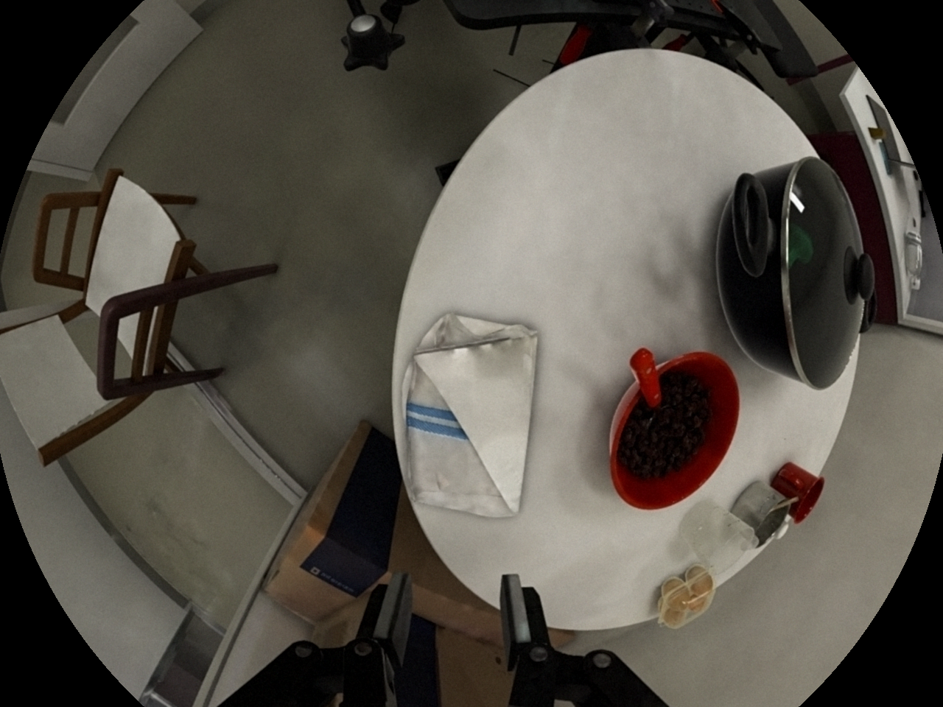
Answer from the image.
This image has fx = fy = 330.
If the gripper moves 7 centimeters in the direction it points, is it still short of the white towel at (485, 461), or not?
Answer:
Yes
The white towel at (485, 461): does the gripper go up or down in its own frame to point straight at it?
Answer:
Down
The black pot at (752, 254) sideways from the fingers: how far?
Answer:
Right by 21.0 centimeters
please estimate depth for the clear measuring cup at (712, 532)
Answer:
About 29.3 centimeters
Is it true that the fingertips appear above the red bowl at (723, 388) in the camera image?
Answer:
No
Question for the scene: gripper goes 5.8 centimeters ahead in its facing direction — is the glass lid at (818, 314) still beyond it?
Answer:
Yes
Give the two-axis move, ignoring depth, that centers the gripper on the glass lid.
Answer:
Right by 31.2 centimeters, then up by 12.2 centimeters
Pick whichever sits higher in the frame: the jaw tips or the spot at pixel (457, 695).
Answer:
The jaw tips
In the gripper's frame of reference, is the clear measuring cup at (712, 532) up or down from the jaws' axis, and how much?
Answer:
Down by 14.7 centimeters
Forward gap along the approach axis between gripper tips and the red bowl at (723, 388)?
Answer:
About 15.9 centimeters
